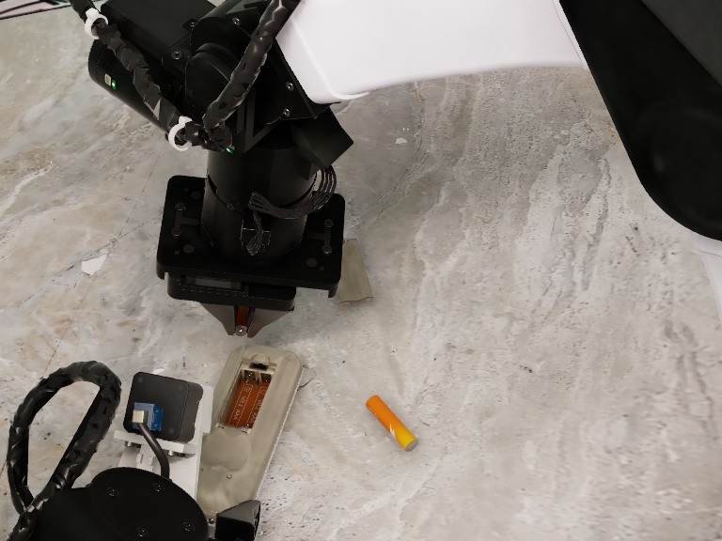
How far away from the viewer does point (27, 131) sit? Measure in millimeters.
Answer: about 1124 mm
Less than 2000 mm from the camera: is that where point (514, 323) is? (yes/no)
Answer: yes
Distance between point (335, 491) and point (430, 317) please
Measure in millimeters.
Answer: about 150 mm
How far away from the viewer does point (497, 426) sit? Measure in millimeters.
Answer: about 911 mm
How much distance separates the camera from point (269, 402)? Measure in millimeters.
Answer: about 907 mm
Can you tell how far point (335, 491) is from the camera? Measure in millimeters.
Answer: about 883 mm
